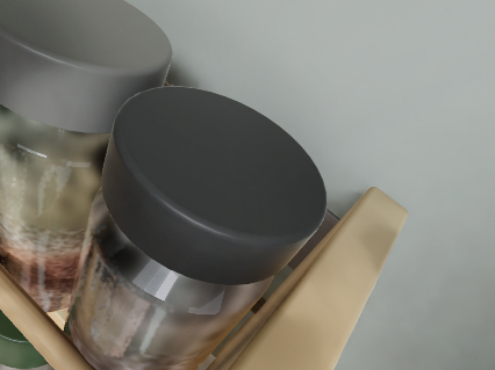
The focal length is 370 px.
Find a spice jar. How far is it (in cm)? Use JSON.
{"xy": [192, 203], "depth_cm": 5.9}
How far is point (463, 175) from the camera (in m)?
0.11
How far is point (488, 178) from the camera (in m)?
0.10
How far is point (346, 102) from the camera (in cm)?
11.7
